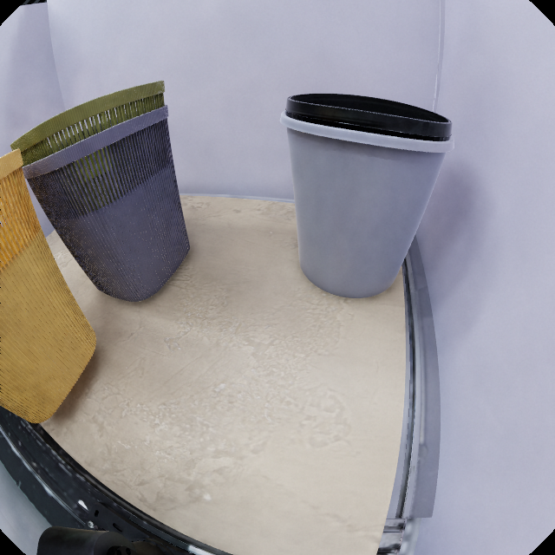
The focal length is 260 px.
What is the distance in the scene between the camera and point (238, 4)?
34.0 centimetres

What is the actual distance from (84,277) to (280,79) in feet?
2.120

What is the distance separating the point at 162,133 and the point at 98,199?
148 millimetres

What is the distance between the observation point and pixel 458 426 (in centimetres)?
22.8

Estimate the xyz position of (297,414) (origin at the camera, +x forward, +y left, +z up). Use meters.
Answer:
(0.291, -0.024, -0.172)

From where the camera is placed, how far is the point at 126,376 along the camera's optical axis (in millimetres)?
327

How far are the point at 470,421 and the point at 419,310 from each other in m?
0.235

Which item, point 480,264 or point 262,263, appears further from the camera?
point 262,263

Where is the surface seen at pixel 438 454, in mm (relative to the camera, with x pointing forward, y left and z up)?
(240, -215, -237)

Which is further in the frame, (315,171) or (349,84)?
(349,84)

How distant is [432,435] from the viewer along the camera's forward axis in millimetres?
262

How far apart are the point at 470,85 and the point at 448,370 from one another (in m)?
0.459

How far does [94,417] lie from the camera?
274mm

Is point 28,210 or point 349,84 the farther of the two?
point 349,84

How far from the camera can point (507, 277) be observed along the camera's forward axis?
8.48 inches

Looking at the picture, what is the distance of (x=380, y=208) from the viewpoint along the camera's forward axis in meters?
0.284

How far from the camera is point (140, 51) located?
0.446 metres
